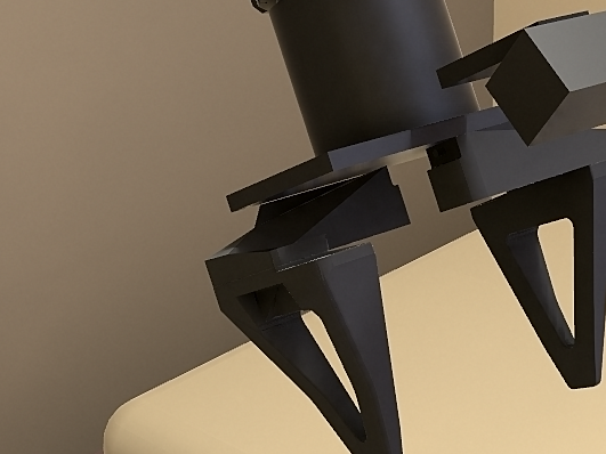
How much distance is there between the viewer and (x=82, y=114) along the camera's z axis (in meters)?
2.26

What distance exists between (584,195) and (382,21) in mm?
93

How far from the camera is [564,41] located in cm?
34.5

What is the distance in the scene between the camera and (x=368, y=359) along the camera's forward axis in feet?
1.26

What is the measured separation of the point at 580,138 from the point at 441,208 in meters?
0.06

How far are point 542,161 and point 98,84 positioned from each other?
6.249 feet

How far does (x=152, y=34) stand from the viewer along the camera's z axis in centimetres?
232.5

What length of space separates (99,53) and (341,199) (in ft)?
6.15

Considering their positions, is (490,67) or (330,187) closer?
(490,67)

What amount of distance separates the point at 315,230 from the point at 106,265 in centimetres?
198.2

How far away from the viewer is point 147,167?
2390 mm

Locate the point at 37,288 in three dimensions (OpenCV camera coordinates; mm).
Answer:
(-450, 104, 2276)

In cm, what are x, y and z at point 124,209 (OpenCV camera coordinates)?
(-31.7, -3.2, 237.5)

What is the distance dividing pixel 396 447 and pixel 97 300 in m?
2.02

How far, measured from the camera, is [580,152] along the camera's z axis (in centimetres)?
43.3

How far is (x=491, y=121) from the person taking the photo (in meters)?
0.41

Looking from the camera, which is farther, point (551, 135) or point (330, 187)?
point (330, 187)

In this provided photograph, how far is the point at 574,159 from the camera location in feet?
1.41

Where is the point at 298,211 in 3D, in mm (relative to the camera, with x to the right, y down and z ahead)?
(-1, -5, 434)

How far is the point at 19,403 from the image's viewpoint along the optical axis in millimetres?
2309
